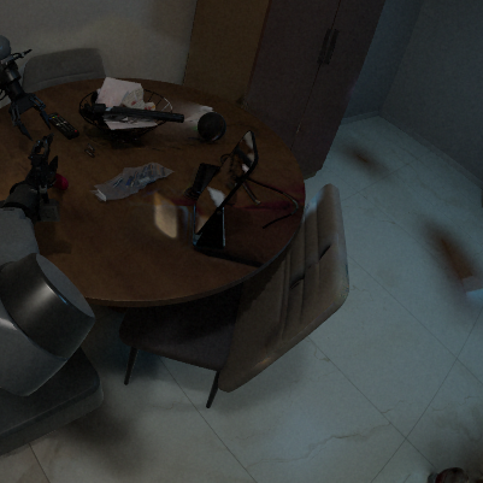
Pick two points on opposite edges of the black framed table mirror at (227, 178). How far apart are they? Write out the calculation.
Real size ≈ 28.7 cm
Endpoints: (201, 246), (245, 132)
Size in the image = sqrt((245 - 201)^2 + (246 - 132)^2) = 122 px
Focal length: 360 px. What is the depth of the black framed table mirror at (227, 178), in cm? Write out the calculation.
Depth = focal length * real size / size in the image = 360 * 28.7 / 122 = 84.7 cm
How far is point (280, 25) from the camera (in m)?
1.45
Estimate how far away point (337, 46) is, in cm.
179.2
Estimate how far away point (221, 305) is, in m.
1.12
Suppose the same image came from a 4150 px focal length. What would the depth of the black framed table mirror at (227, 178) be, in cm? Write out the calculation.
Depth = focal length * real size / size in the image = 4150 * 28.7 / 122 = 976.3 cm
